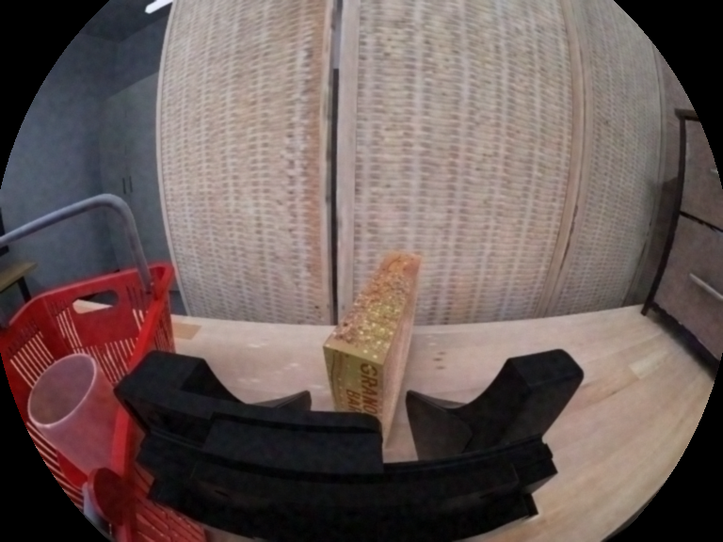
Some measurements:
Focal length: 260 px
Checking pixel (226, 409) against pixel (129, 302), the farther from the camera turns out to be pixel (129, 302).
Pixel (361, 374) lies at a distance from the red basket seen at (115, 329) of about 0.242 m.
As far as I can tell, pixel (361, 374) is 0.130 m from the camera.
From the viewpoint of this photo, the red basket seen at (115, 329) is 0.161 m away.
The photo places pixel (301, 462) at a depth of 0.030 m.
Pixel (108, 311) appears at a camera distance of 0.156 m.
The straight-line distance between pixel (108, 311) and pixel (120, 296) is 0.023 m.
